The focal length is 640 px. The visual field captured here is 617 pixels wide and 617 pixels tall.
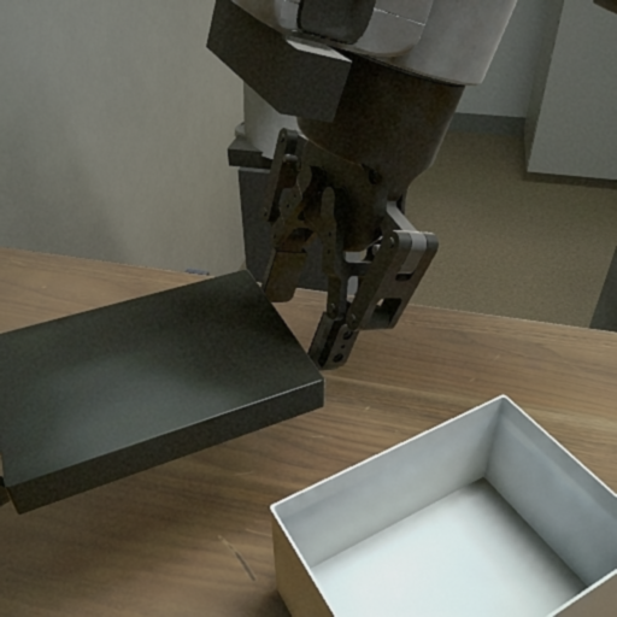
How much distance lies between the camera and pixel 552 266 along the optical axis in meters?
2.174

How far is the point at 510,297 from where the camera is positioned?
2.042 m

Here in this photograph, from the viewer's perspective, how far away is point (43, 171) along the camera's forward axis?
1.109 m

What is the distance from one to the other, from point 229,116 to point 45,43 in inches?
34.55

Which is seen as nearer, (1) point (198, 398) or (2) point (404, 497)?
(1) point (198, 398)

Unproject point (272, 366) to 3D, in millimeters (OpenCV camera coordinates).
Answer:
(-19, 32, 346)

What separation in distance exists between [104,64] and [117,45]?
6.5 cm

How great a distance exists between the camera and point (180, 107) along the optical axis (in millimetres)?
1586

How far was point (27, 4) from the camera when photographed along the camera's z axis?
101.4 centimetres

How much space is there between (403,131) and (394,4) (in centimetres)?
5.7

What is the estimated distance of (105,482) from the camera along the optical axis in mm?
311

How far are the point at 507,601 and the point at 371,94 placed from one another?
11.19 inches

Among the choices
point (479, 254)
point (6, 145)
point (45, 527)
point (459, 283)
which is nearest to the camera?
point (45, 527)

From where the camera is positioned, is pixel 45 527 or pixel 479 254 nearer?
pixel 45 527

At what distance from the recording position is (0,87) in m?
0.982

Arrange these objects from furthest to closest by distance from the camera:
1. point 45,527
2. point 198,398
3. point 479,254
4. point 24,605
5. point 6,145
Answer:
point 479,254
point 6,145
point 45,527
point 24,605
point 198,398

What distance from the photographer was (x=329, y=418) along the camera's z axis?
0.473 m

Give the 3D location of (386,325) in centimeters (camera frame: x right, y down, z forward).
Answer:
(4.0, 0.9, 33.0)

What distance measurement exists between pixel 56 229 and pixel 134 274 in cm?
62.4

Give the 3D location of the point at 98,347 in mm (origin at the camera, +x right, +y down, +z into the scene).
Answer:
(-118, 22, 359)

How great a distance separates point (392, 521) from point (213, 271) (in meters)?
1.616

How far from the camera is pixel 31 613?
361 mm

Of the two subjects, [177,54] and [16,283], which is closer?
[16,283]
